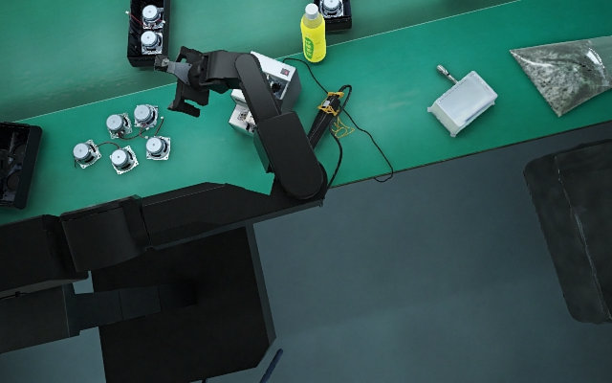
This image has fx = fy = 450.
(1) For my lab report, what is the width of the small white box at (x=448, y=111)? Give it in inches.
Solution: 4.0 inches
